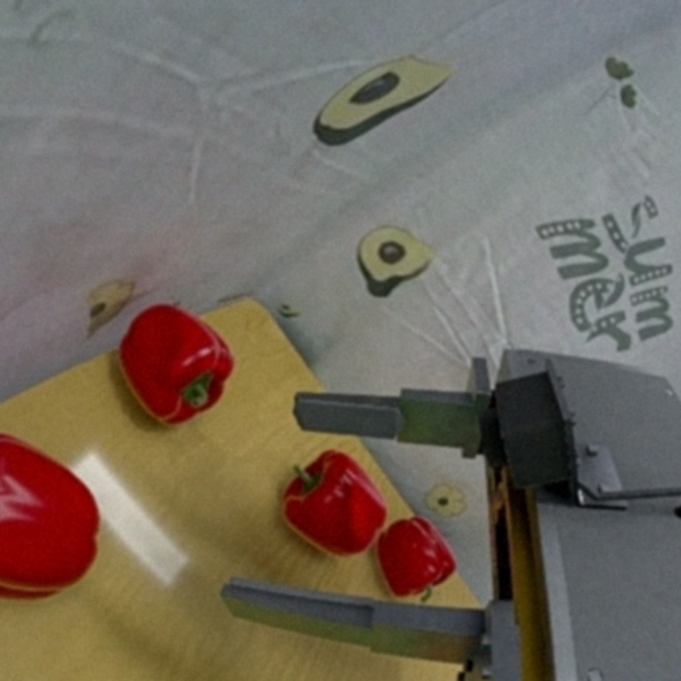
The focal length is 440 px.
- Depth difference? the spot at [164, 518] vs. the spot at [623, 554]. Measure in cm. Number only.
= 17.4
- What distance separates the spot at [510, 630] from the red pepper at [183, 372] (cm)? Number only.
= 23.8
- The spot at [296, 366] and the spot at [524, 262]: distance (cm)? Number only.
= 27.3
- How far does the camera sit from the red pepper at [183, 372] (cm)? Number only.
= 26.7
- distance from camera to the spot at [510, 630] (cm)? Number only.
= 8.1
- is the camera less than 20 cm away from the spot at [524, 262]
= No
